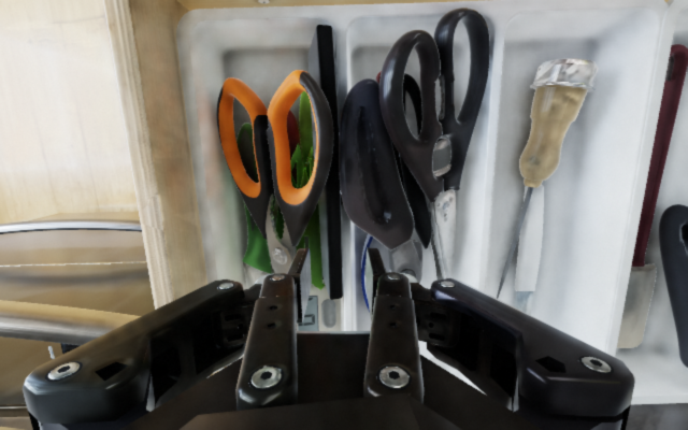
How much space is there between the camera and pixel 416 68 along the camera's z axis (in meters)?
0.228

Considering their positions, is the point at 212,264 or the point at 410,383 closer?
the point at 410,383

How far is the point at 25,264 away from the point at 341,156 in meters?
0.637

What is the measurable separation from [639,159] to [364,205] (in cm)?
17.6

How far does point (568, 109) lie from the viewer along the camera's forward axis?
20.3cm

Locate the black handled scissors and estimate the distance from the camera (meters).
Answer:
(442,208), 0.219 meters

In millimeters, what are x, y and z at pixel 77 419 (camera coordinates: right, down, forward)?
(-56, 43, 66)

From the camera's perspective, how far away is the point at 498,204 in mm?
249

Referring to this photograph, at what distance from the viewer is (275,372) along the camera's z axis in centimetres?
6.3

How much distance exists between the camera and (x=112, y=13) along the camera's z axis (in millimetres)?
148

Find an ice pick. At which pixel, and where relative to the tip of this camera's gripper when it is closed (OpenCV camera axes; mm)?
(554, 115), offset (142, -93, 41)

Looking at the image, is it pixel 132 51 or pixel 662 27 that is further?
pixel 662 27

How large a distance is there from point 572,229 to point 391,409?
0.282 meters

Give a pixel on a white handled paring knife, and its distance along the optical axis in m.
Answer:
(533, 214), 0.242 m

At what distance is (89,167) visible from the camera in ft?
3.256

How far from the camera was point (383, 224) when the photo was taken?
0.199 m

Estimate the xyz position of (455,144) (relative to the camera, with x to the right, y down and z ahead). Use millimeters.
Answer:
(73, -46, 205)

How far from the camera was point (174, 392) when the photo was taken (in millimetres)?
93

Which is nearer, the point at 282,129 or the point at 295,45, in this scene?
the point at 282,129
